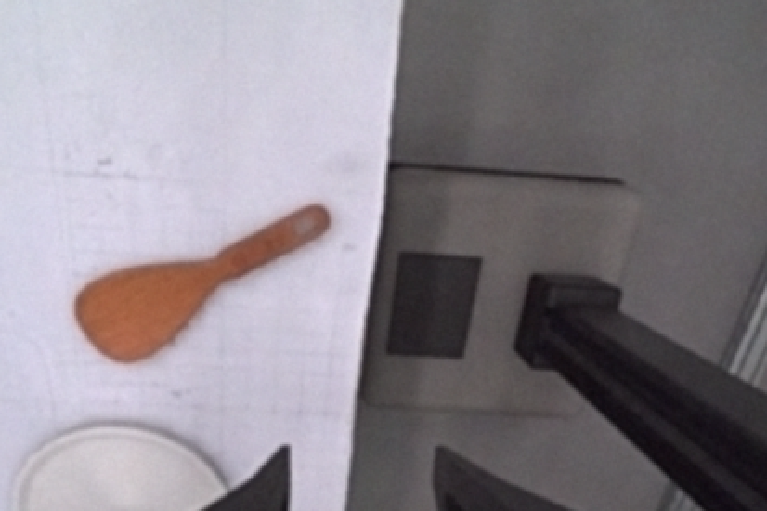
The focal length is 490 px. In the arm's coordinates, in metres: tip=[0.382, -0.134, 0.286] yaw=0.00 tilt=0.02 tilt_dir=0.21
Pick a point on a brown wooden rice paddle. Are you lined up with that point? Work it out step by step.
Brown wooden rice paddle: pixel (140, 294)
Where the gripper would land: (327, 262)
Error right in the image: about -0.151 m
Error up in the image: about -0.024 m
Image right, in the arm's axes = (cos(yaw), sin(yaw)) = (cos(0.00), sin(0.00)) = (1.000, 0.000)
Image up, in the arm's axes = (-sin(yaw), cos(yaw)) = (0.000, 1.000)
Move = error right * image right + error up * image up = -0.151 * (1.000, 0.000) + (-0.024) * (0.000, 1.000) = (-0.151, -0.024) m
New position = tip + move = (0.382, -0.134) + (-0.151, -0.024) = (0.231, -0.158) m
Distance to move = sqrt((-0.151)^2 + (-0.024)^2) = 0.153 m
Lined up (within 0.02 m)? 0.153 >= 0.02, so no
